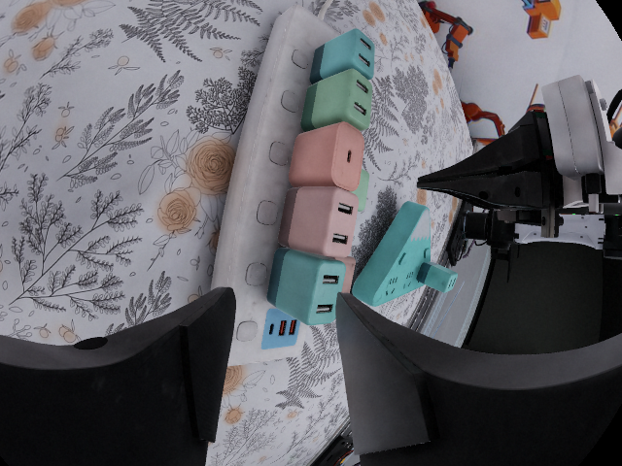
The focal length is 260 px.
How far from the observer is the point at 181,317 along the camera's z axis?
0.203 feet

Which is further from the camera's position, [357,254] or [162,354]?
[357,254]

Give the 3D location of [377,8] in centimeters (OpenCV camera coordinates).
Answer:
(11.2, -34.8, 28.6)

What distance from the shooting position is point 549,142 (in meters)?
0.102

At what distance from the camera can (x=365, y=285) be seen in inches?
10.64

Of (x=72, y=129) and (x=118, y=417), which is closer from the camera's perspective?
(x=118, y=417)

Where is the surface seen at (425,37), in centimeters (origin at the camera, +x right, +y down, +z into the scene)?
(25.1, -40.8, 40.0)

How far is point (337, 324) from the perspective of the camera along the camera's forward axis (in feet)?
0.347

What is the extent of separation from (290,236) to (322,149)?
59 millimetres

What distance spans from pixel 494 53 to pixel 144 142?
0.747 meters

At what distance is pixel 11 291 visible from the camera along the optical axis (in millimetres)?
79

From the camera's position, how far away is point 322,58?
0.548ft

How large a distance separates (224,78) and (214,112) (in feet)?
0.100

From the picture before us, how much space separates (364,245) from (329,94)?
0.593 ft

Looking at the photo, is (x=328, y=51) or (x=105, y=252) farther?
(x=328, y=51)

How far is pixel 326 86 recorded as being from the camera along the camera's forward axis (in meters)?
0.160

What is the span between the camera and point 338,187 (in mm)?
147

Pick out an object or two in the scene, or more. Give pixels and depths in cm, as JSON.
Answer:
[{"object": "pink plug", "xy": [330, 225], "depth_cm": 14.4}, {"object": "green plug", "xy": [343, 104], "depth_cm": 14.6}, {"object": "teal triangular power strip", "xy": [403, 256], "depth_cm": 27.4}, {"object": "teal plug", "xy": [434, 278], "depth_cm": 30.2}, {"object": "white power strip", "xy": [280, 73], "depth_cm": 16.2}, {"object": "salmon plug", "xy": [317, 156], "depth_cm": 15.6}]
